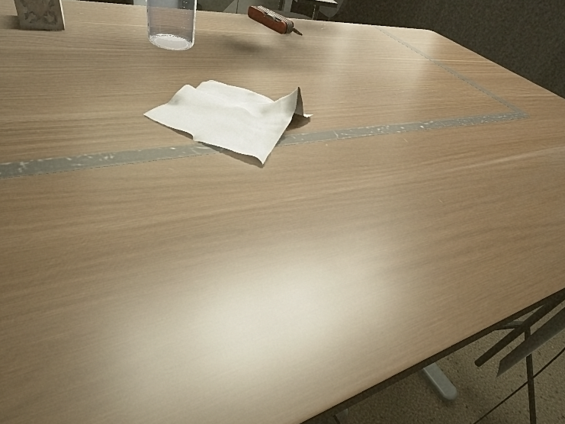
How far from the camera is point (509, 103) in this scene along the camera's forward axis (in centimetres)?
68.4

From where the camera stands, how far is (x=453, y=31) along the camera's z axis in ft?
7.049

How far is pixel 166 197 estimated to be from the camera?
306 millimetres

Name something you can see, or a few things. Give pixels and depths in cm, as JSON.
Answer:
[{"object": "white tissue", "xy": [213, 101], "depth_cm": 42.3}]

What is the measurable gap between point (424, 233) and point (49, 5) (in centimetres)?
56.4

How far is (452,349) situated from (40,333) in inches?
10.72

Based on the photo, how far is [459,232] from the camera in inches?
13.97

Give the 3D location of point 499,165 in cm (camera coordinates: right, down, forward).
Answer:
(28.5, -6.1, 48.1)

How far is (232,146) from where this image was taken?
0.378 metres

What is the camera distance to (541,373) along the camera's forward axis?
4.473ft

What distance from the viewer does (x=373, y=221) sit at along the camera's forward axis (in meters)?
0.341

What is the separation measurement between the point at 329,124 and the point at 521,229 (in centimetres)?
24.6

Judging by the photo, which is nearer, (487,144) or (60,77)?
(60,77)

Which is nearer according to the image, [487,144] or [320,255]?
[320,255]

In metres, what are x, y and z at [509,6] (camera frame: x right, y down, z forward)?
(1.160, -1.049, 1.859)

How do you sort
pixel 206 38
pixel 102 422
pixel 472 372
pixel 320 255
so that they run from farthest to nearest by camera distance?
pixel 472 372 → pixel 206 38 → pixel 320 255 → pixel 102 422

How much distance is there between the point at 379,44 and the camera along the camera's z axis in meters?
0.804

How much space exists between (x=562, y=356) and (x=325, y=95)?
1.564 meters
